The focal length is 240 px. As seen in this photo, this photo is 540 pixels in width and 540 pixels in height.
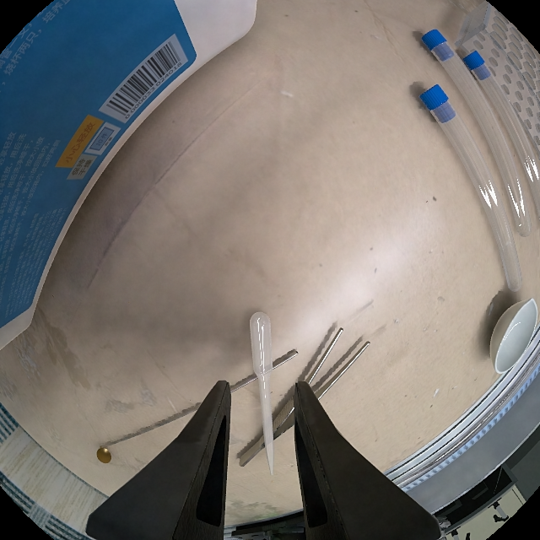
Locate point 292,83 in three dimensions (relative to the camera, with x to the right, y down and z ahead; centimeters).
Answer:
(1.1, -9.4, 9.4)

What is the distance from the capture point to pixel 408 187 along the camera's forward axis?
10.7 centimetres

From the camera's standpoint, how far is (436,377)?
0.456 ft

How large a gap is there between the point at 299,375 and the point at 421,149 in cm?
14.9

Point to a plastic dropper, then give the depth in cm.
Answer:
(259, 318), 11.3 cm

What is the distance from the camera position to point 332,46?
3.43 inches

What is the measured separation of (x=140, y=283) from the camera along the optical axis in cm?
11.7

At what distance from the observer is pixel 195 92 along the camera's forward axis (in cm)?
9.4

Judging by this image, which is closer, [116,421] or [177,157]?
[177,157]

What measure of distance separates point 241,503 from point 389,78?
40.6cm

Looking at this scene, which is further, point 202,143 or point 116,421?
point 116,421

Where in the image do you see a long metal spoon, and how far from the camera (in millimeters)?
(104,455), 154 millimeters

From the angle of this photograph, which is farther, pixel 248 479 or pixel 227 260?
pixel 248 479

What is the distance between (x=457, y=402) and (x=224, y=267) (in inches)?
9.36

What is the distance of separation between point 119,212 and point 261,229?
78mm

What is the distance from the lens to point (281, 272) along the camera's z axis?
0.384 ft

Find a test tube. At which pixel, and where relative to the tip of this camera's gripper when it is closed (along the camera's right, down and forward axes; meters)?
(521,224), offset (0.187, -0.086, 0.010)

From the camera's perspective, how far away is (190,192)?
0.350 feet

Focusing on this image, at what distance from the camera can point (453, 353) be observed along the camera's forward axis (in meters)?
0.13

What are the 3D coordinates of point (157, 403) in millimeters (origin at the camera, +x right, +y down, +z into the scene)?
(-80, 95, 138)

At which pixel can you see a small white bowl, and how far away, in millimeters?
[515, 323], 127 millimeters
